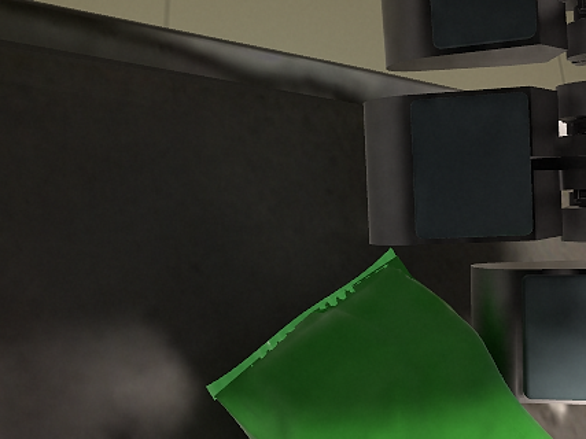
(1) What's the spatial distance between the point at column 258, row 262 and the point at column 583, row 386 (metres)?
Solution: Around 0.076 m, point to point.
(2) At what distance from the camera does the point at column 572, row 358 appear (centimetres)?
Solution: Somewhere near 12.3 cm.
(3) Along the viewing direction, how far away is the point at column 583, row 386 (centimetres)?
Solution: It's 12.3 cm away.
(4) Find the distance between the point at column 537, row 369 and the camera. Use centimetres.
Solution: I'd estimate 12.4 cm.
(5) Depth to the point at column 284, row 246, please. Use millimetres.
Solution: That's 171 mm.
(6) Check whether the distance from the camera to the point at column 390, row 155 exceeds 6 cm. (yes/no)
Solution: Yes.
